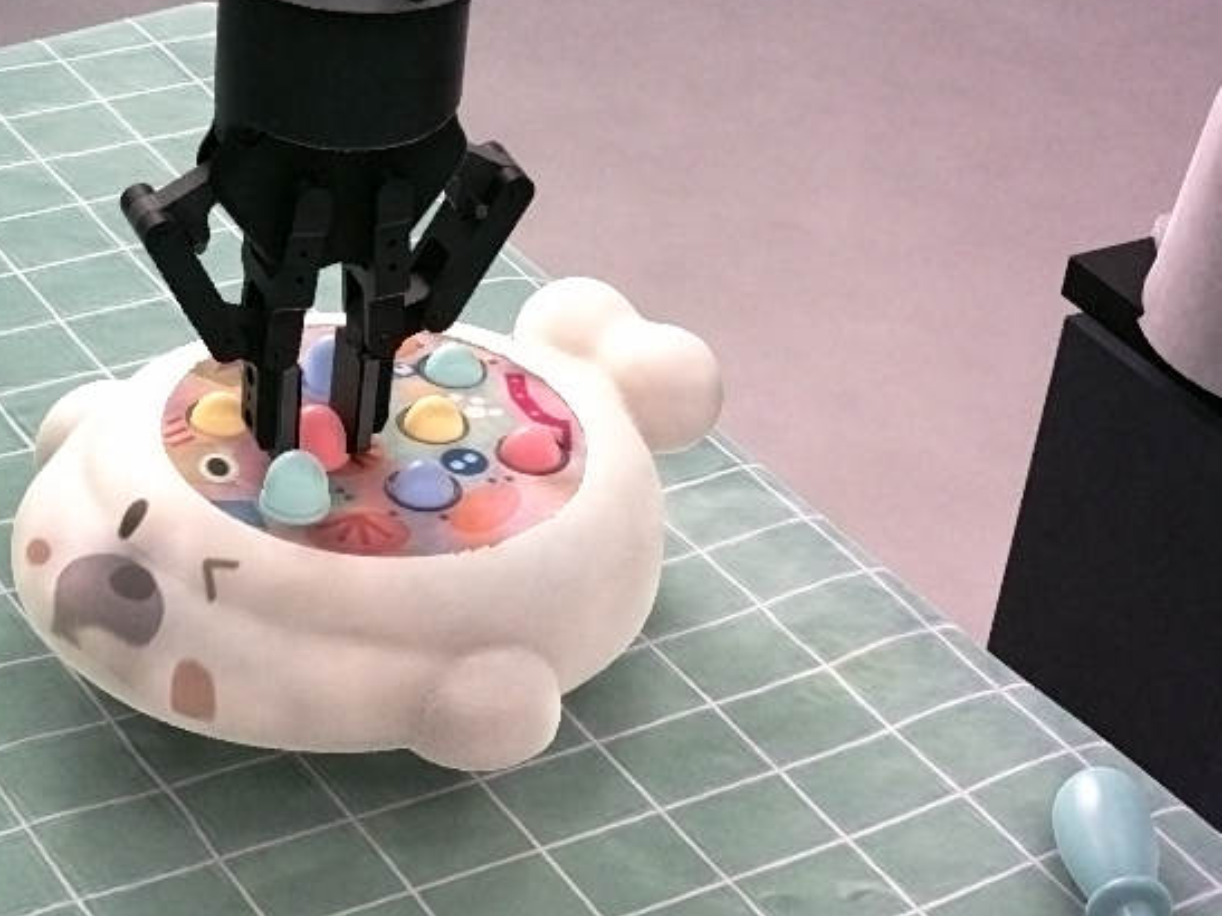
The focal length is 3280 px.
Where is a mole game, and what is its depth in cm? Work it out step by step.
Position in the image: (483, 633)
Edges: (35, 468), (663, 539)
Size in pixels = sqrt((663 - 35)^2 + (539 - 468)^2) = 632 px
Physical size ≈ 20.8 cm
Distance = focal length * physical size / size in pixels = 3280 * 20.8 / 632 = 107.9 cm
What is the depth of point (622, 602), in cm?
106.3
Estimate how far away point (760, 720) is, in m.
1.113
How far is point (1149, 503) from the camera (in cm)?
134.5
